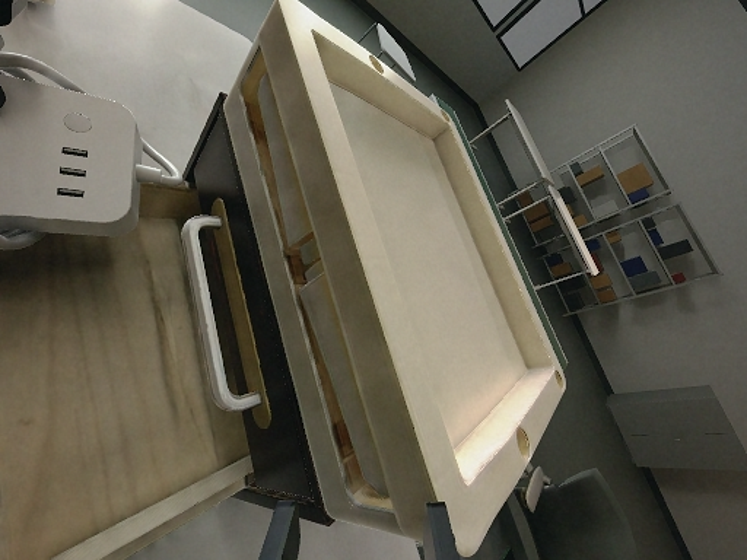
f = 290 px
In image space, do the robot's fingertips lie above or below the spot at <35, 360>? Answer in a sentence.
The robot's fingertips appear below the spot at <35, 360> in the photo.
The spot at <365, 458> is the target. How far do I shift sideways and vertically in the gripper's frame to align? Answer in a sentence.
To line the gripper up with the spot at <365, 458> in its own frame, it should move 0.1 inches to the left and 1.7 inches down.
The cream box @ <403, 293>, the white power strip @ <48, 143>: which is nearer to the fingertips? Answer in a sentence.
The cream box, it's closer.
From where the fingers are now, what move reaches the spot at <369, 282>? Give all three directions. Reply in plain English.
Estimate: 0.1 inches to the right, 2.7 inches up and 2.5 inches forward.
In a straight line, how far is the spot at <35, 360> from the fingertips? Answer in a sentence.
The spot at <35, 360> is 13.1 inches away.
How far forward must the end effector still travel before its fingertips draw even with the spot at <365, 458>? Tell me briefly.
Approx. 2.6 inches.
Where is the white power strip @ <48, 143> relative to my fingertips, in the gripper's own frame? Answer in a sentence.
The TCP reaches the white power strip @ <48, 143> after a tool-frame translation of 7.5 inches to the left, 5.6 inches up and 4.4 inches forward.
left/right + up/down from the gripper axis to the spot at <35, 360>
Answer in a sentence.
The in-plane displacement from the gripper axis to the spot at <35, 360> amounts to 11.6 inches to the left and 1.1 inches down.
